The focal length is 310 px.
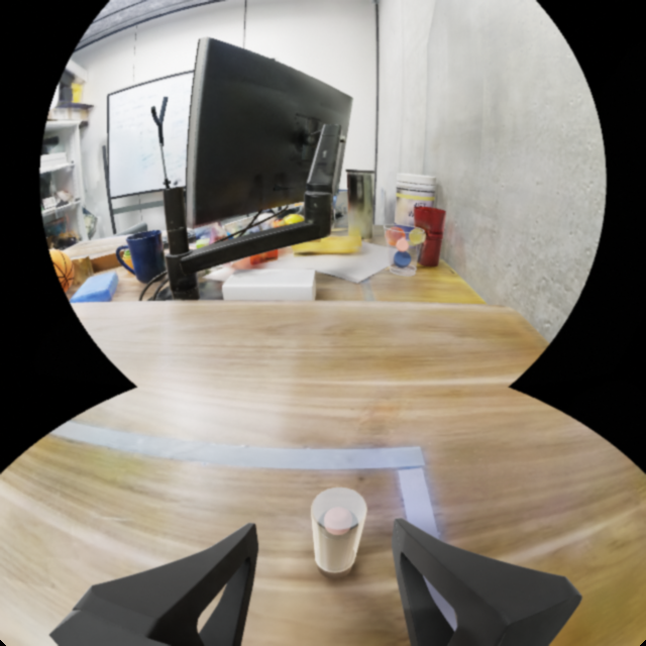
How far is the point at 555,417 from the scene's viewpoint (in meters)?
0.219

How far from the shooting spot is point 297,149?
0.695m

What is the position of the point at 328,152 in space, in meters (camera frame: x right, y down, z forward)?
(0.011, -0.334, 0.551)

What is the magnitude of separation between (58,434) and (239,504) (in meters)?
0.183

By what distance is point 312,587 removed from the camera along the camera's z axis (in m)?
0.122

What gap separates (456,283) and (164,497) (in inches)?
24.70

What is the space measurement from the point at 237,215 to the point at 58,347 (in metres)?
0.726

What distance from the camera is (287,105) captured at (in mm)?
591

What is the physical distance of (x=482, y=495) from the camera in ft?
0.547

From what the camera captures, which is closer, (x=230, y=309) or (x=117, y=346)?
(x=117, y=346)

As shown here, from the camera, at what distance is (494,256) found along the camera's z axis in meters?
0.508

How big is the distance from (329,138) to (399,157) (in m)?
0.864

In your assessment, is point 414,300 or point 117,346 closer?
point 117,346

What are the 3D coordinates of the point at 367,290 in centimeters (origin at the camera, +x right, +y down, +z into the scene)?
(8.3, -6.1, 57.1)

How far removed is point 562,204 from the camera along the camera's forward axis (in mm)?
302

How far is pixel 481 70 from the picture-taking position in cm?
43.1

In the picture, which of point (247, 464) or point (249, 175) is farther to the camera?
point (249, 175)
